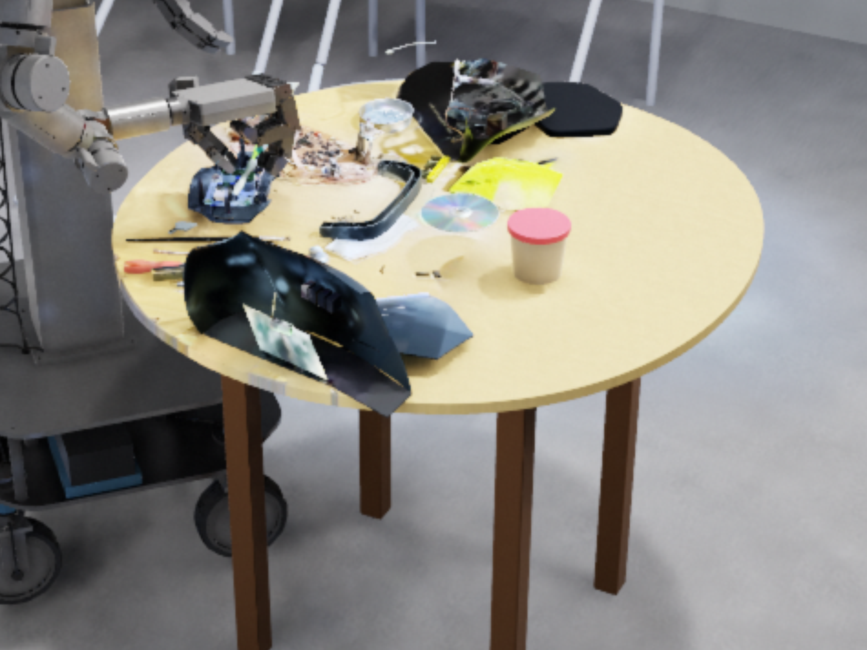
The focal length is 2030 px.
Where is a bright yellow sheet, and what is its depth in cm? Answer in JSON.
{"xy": [504, 176], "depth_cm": 315.8}
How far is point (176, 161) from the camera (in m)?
3.27
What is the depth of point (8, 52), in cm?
266.5
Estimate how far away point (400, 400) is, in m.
2.69
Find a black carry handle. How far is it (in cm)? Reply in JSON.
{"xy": [396, 168], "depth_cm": 320.1}
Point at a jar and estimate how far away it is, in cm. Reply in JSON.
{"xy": [546, 252], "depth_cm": 290.3}
